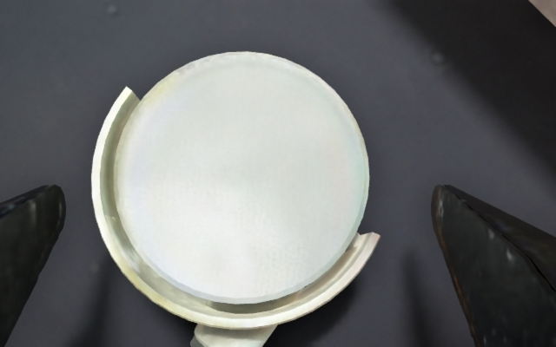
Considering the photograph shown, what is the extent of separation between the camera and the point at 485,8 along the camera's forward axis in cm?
13.3

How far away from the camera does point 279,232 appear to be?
0.086 metres

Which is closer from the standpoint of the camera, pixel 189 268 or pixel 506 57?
pixel 189 268

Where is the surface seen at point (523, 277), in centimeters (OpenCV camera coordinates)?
(2.7, 1.1, 5.9)

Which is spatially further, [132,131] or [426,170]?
[426,170]

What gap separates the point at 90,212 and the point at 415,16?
91 mm

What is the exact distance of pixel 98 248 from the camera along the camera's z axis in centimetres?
12.3

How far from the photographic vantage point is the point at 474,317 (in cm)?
7.4

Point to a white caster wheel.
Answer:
(273, 219)

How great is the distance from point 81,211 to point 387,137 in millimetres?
73

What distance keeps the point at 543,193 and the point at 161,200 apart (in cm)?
8.8

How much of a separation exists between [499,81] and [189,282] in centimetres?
8.9

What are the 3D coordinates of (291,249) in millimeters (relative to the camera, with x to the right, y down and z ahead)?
(2, 12, 86)

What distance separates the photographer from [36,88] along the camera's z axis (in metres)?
0.130

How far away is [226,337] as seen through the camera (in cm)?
9.5

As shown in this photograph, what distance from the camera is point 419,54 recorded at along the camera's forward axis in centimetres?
13.1

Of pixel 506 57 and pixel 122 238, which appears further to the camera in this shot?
pixel 506 57

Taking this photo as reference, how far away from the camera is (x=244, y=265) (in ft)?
0.281
